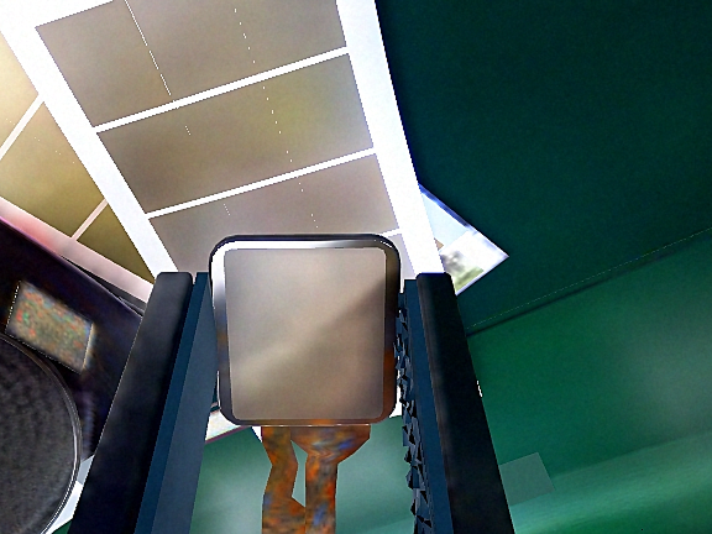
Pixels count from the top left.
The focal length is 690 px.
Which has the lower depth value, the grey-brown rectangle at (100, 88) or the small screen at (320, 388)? The small screen.
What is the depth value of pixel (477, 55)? 216 millimetres.
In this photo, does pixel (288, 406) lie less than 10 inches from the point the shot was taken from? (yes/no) Yes.
